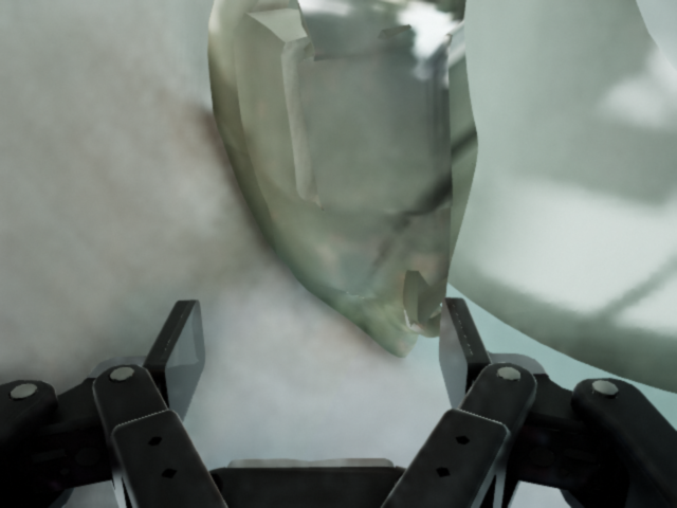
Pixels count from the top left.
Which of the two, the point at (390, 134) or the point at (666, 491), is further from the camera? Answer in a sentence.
Checking the point at (390, 134) against the point at (666, 491), the farther from the camera turns out to be the point at (390, 134).
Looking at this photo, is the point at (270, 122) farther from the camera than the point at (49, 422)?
Yes
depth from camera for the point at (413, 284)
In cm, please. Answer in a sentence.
Measured from the camera, the point at (413, 284) is 20.2cm away.
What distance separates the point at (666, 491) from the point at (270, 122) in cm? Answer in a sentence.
The point at (666, 491) and the point at (270, 122) sit about 13.4cm from each other.
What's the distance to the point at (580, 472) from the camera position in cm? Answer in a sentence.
Relative to the camera, the point at (580, 472) sits at a depth of 12.1cm.
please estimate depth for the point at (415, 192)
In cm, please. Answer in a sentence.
From the lens, the point at (415, 192) is about 16.6cm away.
